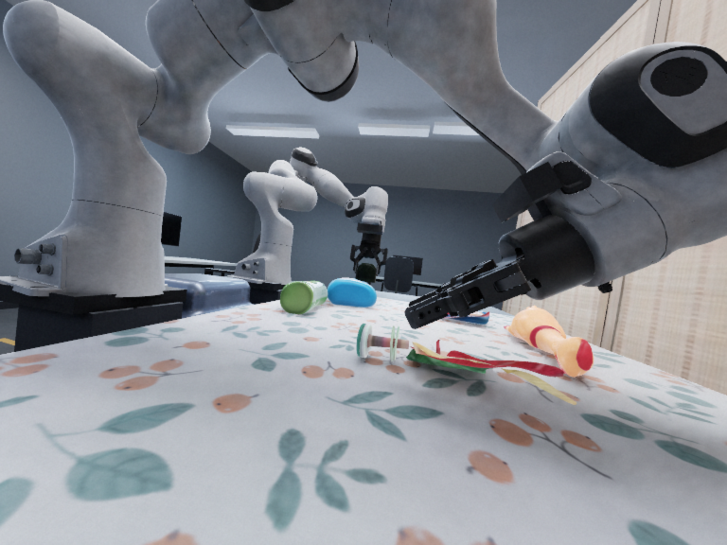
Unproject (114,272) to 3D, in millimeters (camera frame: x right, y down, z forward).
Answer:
(-381, -1, 379)

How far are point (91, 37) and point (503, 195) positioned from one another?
566 millimetres

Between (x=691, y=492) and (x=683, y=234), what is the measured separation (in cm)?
18.1

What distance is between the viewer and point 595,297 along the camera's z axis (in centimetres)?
69.8

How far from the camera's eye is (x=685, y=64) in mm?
187

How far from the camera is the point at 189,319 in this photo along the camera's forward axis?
360 mm

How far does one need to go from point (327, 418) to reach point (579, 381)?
0.319 meters

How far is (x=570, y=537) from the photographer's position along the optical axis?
106 mm

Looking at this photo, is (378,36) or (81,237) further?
(81,237)

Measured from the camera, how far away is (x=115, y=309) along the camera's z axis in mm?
377

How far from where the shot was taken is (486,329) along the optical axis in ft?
1.874

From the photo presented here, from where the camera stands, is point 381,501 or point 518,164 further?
point 518,164

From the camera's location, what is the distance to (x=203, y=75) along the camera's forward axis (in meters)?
0.377

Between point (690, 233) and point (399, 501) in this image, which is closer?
point (399, 501)

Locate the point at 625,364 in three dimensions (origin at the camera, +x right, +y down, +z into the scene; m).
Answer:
(0.419, 0.148, 0.397)

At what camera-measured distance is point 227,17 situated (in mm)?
331

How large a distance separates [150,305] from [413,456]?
49.2 cm
